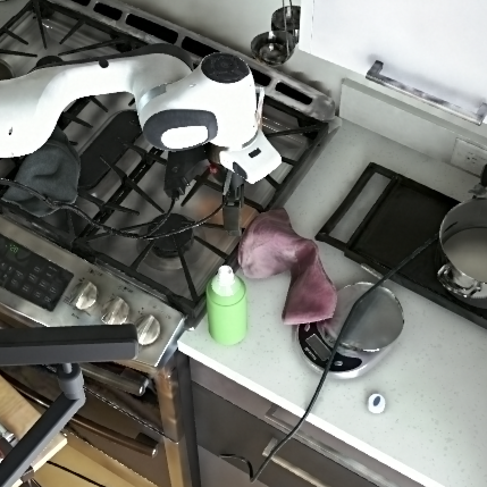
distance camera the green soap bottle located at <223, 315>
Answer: 1.81m
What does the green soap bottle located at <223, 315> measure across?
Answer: 0.07m
